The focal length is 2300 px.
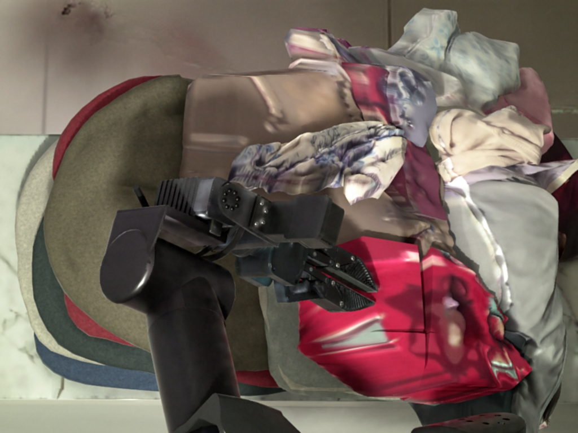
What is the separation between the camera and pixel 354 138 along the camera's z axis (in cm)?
255.9

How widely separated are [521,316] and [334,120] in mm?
304

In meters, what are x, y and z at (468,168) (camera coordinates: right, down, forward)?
(0.203, -0.054, 2.598)

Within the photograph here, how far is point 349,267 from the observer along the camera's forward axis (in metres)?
2.46

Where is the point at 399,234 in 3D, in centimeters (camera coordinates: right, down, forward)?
(12.3, 2.0, 255.6)

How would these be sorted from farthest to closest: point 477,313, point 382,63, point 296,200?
1. point 382,63
2. point 477,313
3. point 296,200

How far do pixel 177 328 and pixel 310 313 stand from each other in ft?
1.08

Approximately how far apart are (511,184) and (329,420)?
53.4cm

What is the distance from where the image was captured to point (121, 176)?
2.62 m

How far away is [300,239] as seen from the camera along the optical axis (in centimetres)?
228.4

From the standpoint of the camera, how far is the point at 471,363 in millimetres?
2530

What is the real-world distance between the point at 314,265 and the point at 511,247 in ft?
0.82

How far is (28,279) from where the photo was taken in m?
2.72

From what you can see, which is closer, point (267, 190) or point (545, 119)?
point (267, 190)

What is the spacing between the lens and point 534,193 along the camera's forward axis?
258.0 cm

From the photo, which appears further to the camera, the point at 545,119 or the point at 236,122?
the point at 545,119

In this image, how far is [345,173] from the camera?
253.9cm
